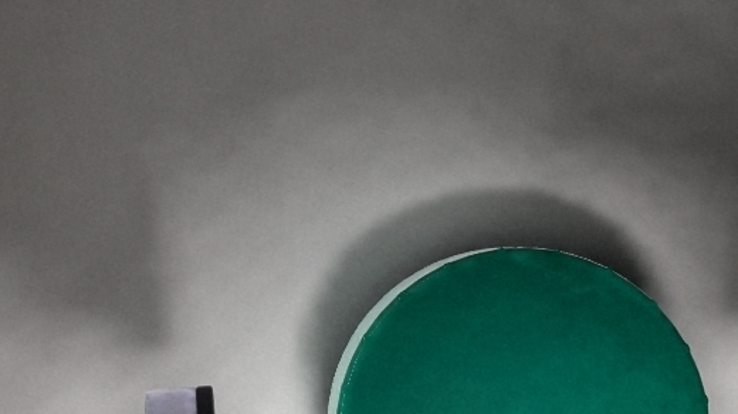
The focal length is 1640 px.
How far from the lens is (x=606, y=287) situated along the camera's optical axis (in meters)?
0.18

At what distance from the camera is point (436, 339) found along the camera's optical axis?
0.18m

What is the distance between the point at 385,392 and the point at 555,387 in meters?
0.02

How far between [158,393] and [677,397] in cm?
5.9

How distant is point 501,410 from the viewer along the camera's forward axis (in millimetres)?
178

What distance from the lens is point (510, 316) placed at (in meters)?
0.18

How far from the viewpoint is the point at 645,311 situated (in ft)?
0.59

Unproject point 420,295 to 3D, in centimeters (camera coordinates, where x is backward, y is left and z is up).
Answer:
(-17.8, -0.6, -1.0)

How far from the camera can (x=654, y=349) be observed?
180mm

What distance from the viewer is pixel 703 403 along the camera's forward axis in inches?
7.08

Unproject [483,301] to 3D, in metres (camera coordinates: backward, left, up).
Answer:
(-0.179, -0.012, -0.010)

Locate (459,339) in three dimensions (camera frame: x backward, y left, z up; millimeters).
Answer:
(-178, -10, -14)

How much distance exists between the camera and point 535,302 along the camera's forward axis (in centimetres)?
17.9

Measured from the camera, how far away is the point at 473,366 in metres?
0.18
